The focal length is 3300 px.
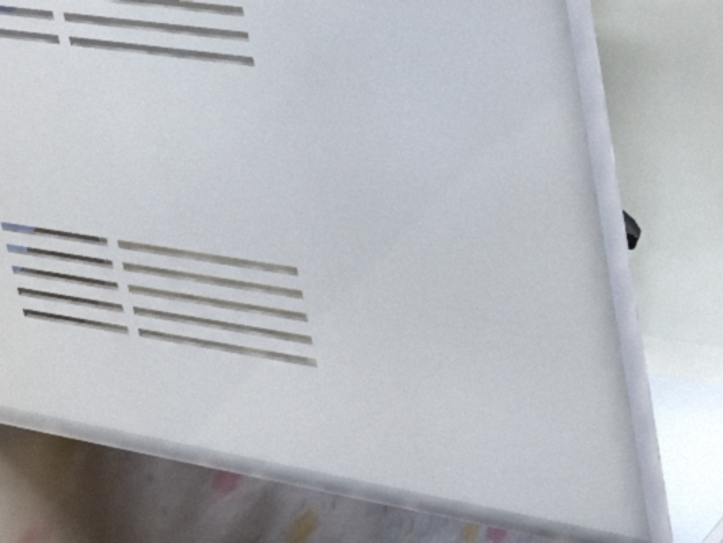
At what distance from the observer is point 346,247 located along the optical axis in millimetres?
571

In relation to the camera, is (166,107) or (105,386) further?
(105,386)

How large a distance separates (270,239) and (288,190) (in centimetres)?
1.2

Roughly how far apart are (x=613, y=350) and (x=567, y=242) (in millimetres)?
21

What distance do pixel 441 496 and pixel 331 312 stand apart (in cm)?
3.9

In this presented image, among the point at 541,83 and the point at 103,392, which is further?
the point at 103,392

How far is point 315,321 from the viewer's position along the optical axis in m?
0.584

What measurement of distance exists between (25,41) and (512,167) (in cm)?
10.0

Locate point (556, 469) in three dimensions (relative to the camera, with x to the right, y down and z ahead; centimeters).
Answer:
(3.4, 3.4, 56.9)

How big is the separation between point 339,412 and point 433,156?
63mm

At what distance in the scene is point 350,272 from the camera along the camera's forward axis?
1.880 ft

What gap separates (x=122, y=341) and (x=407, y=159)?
8.7 cm

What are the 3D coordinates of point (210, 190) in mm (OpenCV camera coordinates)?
(-27, -14, 582)

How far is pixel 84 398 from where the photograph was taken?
0.628m

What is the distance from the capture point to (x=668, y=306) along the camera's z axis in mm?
620

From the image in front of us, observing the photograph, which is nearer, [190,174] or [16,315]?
[190,174]

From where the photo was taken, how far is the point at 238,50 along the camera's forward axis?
1.843 ft

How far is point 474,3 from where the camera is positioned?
1.733 feet

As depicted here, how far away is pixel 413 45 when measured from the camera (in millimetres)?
540

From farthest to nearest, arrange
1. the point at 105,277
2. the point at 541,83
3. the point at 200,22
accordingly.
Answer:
the point at 105,277, the point at 200,22, the point at 541,83

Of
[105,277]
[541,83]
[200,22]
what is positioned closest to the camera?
[541,83]

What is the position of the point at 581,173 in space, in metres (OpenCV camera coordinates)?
(0.036, -0.016, 0.534)

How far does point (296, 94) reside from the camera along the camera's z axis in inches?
22.02
